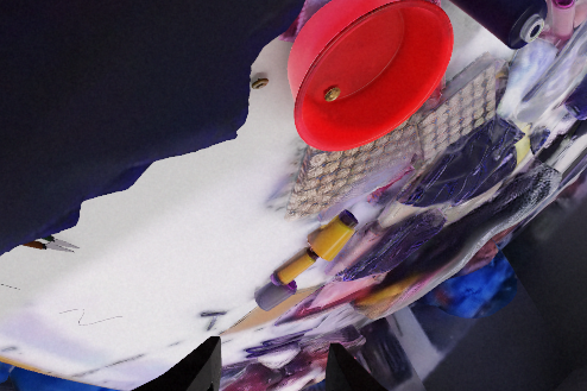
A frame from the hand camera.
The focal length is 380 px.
Prompt: How far apart are the fingertips and the red bowl @ [377, 63]?
Response: 30.4cm.

Prompt: does the tool need to go right to center on point [117, 108]
Reply YES or NO.
Response: NO.

Prompt: The distance from the gripper fingertips to point [296, 76] is what?
Response: 21.1cm in a straight line.

Prompt: Point [117, 108] — how far ahead of the fingertips along the approach axis?
Response: 9.0cm in the pointing direction.

Prompt: Using the camera on my hand, how far up or down is point [117, 108] from where I point?
Response: Nudge it 6.6cm up.

